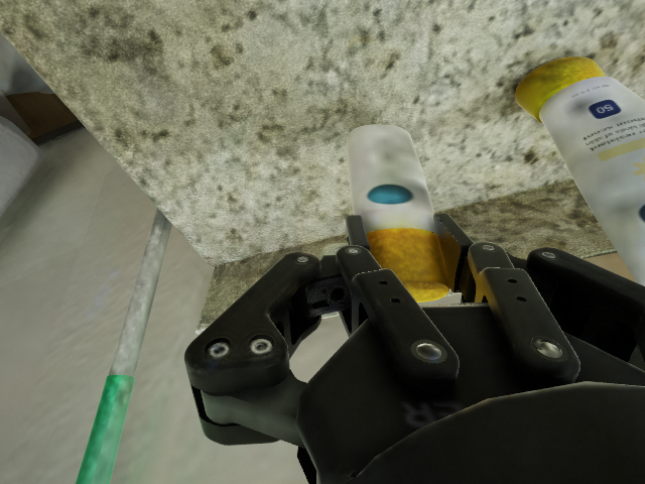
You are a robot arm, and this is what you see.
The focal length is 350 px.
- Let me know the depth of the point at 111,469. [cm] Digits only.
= 23.5
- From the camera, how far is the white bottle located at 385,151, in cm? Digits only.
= 19.6
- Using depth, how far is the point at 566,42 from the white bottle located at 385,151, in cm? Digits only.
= 13.9
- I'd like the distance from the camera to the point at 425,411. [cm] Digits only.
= 6.9
